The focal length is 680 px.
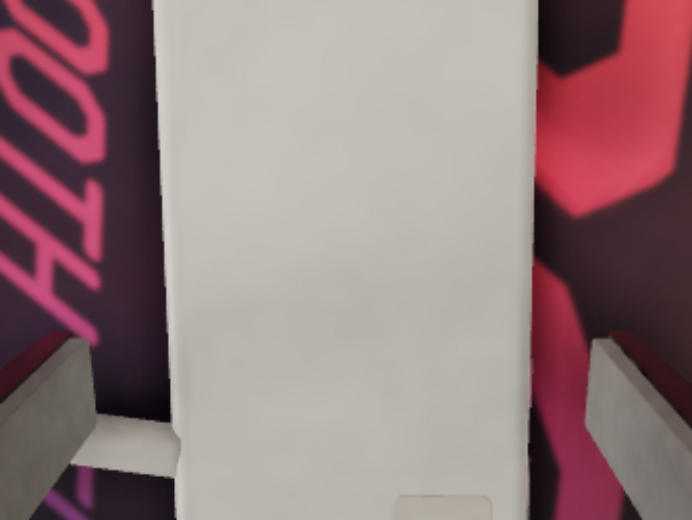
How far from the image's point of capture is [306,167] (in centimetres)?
12.9

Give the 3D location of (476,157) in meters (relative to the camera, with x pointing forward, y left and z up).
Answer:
(0.128, -0.025, 0.020)

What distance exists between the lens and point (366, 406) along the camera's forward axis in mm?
137

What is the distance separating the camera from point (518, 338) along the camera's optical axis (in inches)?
5.28

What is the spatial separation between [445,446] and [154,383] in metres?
0.062

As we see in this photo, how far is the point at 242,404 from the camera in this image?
13.8 centimetres

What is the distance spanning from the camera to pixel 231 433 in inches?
5.46

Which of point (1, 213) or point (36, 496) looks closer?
point (36, 496)

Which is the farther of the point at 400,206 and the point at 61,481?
the point at 61,481

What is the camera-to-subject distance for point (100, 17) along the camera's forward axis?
0.135 metres

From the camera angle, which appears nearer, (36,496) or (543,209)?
(36,496)

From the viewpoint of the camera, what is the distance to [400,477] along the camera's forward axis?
13.9 cm

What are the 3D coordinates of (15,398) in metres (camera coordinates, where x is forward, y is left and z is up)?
(0.102, 0.048, -0.020)

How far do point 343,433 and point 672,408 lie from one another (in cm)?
6.4

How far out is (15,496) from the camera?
9.9 centimetres

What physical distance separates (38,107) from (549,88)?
0.103m

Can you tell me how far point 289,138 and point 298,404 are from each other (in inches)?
2.06

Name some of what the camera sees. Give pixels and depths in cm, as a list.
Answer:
- white phone (325, 394): 13.7 cm
